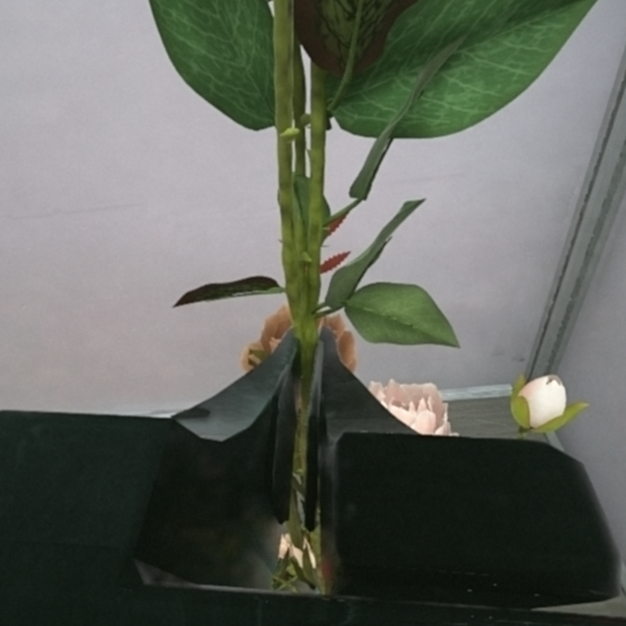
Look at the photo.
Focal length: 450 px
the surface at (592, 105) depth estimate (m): 0.447
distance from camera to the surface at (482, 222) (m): 0.531
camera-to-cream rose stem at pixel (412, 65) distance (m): 0.090
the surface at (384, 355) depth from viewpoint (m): 0.676
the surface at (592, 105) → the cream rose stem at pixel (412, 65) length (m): 0.468
